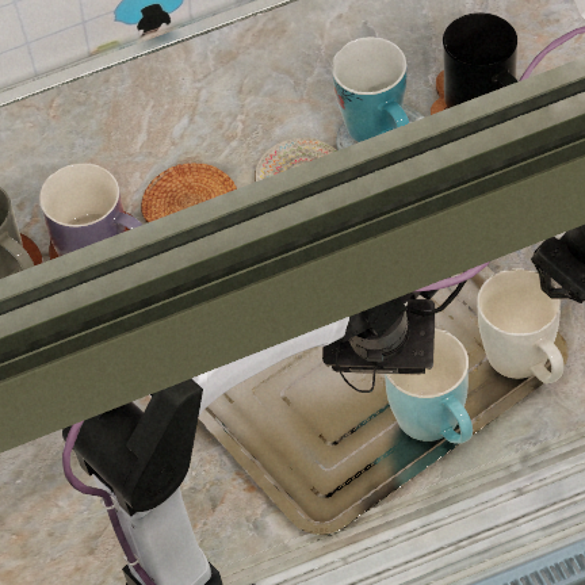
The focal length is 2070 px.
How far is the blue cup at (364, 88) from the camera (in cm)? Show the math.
True size ≈ 8.2 cm
Edges: (336, 98), (407, 74)
Size in the image = √((407 - 336)² + (98 - 74)²) = 75 px
Depth = focal length · true size / size in the image = 2070 · 8.2 / 75 = 226.3 cm
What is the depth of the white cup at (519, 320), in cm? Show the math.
True size ≈ 11.4 cm
Edges: (517, 268), (522, 377)
Size in the image = √((522 - 517)² + (377 - 268)²) = 109 px
Depth = focal length · true size / size in the image = 2070 · 11.4 / 109 = 216.5 cm
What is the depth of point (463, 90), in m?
2.291
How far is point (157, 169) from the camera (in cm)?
235.8
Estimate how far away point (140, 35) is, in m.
2.511
